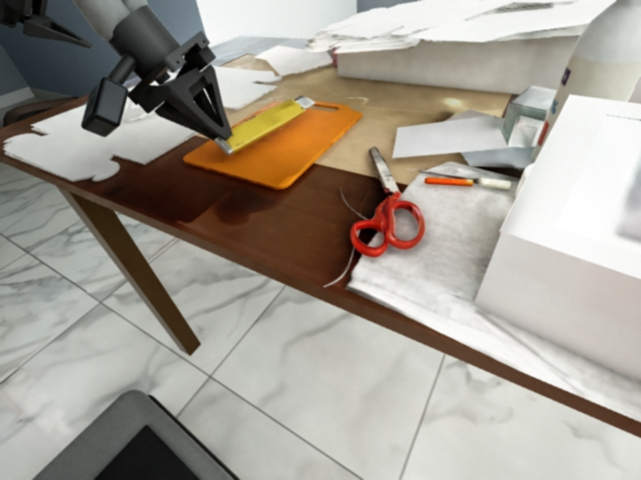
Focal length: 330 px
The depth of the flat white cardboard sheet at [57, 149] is 50 centimetres.
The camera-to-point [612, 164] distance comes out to 19 centimetres.
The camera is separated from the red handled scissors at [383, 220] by 30 centimetres.
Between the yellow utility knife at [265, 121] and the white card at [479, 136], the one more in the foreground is the white card.
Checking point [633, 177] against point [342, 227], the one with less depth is point [633, 177].
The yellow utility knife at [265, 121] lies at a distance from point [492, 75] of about 36 centimetres.
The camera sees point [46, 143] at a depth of 52 centimetres.
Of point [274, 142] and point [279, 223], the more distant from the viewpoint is point [274, 142].
